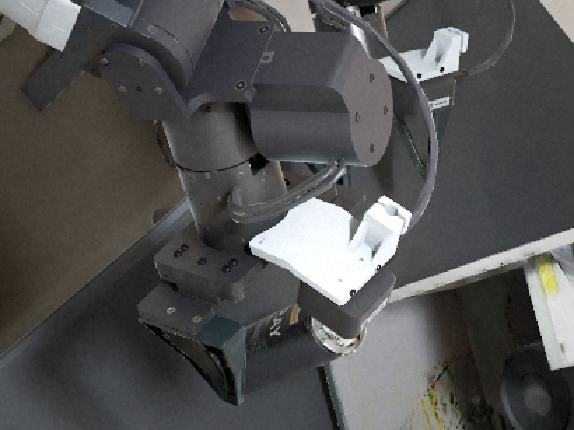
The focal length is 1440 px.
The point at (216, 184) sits 79.8 cm from the camera.
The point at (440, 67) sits 111.0 cm from the camera.
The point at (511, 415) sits 116.3 cm from the camera.
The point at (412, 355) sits 127.3 cm from the camera.
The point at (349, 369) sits 123.3 cm from the camera.
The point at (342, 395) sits 122.2 cm from the camera.
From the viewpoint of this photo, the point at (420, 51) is 114.5 cm away.
